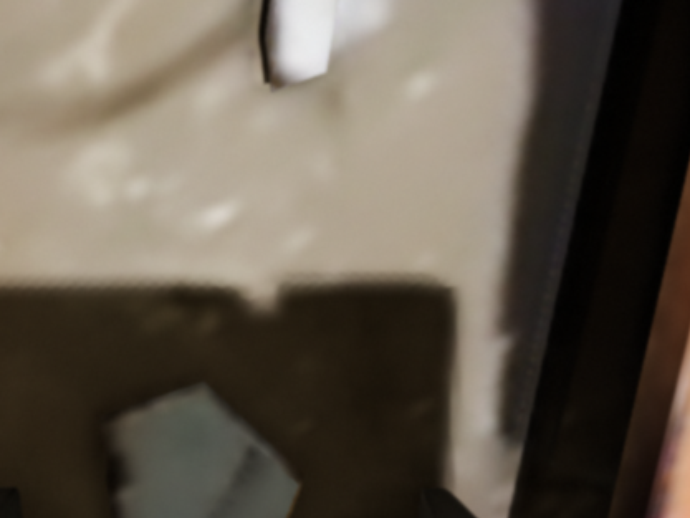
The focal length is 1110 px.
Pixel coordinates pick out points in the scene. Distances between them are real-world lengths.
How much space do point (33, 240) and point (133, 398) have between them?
0.075 ft

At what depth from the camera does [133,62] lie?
11.3 centimetres

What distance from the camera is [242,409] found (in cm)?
13.3

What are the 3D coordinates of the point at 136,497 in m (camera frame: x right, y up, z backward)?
(-0.025, -0.029, -0.135)

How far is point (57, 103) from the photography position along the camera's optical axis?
11.4 centimetres

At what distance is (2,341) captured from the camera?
127 millimetres

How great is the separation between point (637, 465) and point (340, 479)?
3.9 cm

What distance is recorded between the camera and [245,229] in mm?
122

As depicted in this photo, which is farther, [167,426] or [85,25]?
[167,426]

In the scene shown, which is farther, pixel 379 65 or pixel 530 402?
pixel 530 402

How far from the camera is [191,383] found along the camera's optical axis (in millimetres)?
131

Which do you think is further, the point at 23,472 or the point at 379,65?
the point at 23,472

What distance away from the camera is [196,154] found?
0.118 meters

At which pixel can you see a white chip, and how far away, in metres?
(297, 30), 0.109 metres

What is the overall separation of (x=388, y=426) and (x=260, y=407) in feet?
0.051

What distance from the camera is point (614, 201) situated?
0.406 ft

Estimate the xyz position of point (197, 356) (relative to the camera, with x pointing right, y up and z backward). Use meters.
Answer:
(-0.017, -0.011, -0.129)

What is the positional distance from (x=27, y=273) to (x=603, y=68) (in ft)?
0.218
